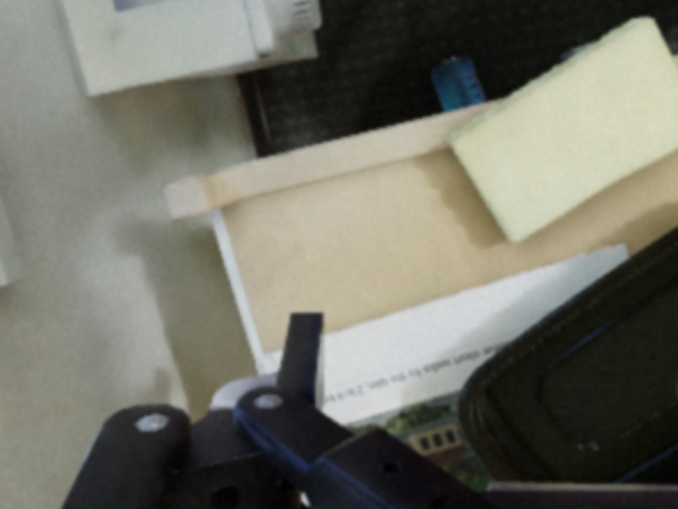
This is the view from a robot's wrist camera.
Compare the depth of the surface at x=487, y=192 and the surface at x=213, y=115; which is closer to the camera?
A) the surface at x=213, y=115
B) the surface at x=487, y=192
B
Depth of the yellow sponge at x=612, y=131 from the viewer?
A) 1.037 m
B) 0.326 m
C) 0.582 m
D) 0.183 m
B
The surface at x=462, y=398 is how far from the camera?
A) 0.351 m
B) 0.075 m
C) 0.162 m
A
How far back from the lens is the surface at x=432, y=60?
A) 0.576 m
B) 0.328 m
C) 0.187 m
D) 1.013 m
D
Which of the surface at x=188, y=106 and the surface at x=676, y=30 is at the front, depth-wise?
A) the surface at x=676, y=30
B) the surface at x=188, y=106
B
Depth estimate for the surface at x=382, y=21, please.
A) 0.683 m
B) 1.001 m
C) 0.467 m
B
